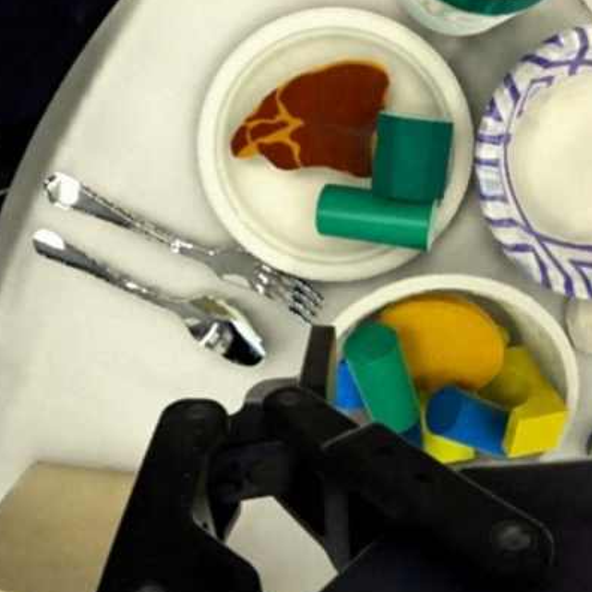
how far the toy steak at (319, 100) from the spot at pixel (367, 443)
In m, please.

about 0.231 m

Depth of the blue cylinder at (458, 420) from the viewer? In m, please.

about 0.282 m

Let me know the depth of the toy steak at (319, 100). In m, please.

about 0.284 m

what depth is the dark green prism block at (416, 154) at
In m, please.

about 0.261 m

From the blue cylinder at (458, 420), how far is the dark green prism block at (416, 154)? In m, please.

about 0.140 m

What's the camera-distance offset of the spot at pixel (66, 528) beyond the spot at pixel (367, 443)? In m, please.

about 0.269 m

